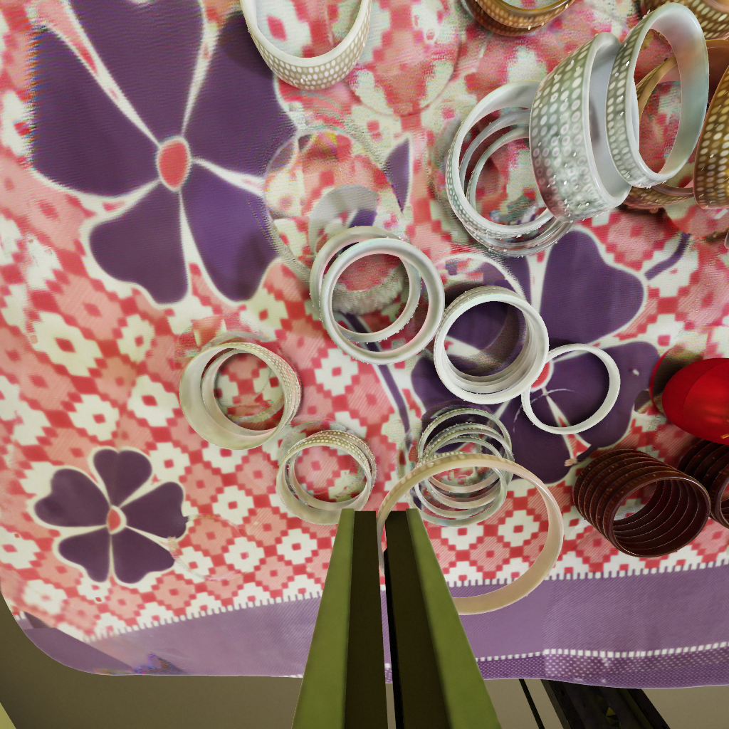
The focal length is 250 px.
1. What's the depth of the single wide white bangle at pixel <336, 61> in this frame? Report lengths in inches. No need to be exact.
about 5 inches
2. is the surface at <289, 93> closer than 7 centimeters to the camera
no
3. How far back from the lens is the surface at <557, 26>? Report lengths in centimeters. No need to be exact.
about 13 centimeters
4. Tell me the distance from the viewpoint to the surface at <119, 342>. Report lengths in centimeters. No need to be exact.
about 17 centimeters
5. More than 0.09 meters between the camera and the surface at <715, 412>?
yes
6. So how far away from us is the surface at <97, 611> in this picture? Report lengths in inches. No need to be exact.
about 9 inches
